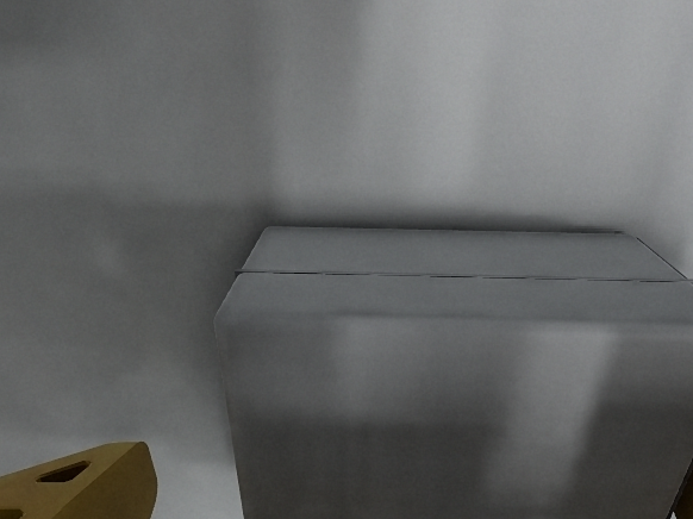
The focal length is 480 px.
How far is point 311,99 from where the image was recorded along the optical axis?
0.085 metres

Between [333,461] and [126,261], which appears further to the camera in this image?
[126,261]

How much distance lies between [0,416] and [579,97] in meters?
0.150

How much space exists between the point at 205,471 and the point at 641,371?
4.29 inches

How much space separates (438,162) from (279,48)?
0.034 m

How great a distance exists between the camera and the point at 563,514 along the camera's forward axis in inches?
3.07

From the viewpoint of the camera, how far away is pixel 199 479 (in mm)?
130

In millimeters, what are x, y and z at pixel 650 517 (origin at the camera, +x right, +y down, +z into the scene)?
(51, 43, 77)

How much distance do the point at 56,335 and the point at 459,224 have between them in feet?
0.304

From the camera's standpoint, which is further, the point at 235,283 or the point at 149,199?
the point at 149,199

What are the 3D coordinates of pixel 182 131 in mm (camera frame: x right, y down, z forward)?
(-30, -23, 89)

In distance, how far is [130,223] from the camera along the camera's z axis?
0.098m

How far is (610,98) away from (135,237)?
94 millimetres

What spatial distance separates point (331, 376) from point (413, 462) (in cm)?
2.1

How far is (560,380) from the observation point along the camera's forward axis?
0.216 feet

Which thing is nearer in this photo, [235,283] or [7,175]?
[235,283]

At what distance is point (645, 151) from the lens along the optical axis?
8.5cm

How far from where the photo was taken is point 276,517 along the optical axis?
3.23 inches

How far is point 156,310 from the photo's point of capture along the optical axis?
0.107 meters

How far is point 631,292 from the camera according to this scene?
70 mm

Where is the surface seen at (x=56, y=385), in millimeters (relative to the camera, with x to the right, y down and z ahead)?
(-69, 30, 118)
